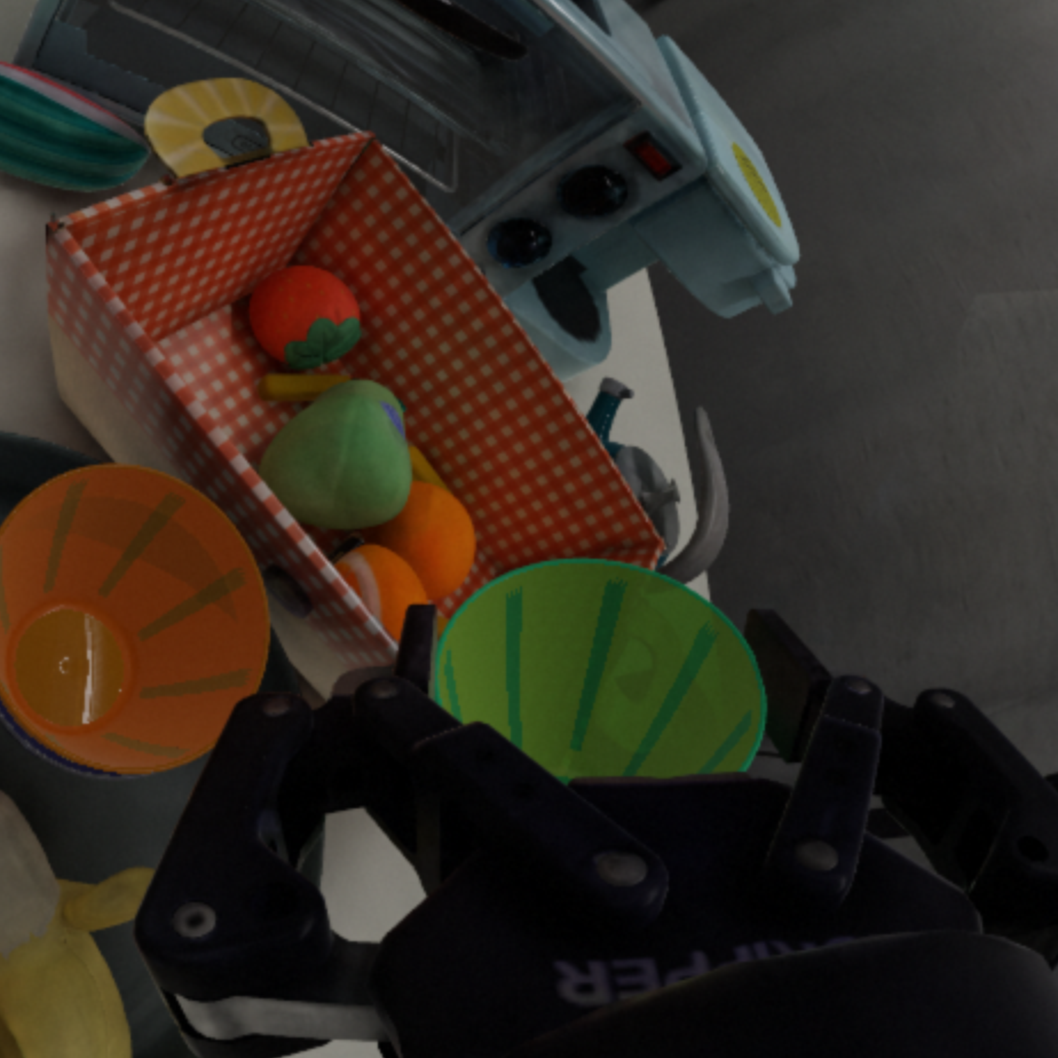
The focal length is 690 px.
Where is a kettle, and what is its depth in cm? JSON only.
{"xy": [711, 500], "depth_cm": 36.1}
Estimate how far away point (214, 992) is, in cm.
6.9
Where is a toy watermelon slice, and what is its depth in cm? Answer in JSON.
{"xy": [14, 108], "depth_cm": 19.5}
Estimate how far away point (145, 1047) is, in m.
0.20
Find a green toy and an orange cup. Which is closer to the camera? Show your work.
Green toy: pixel (369, 466), depth ≈ 27.0 cm
Orange cup: pixel (147, 646), depth ≈ 21.9 cm
Comparison: 21.9 < 27.0
Closer: orange cup
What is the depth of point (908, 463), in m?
0.84
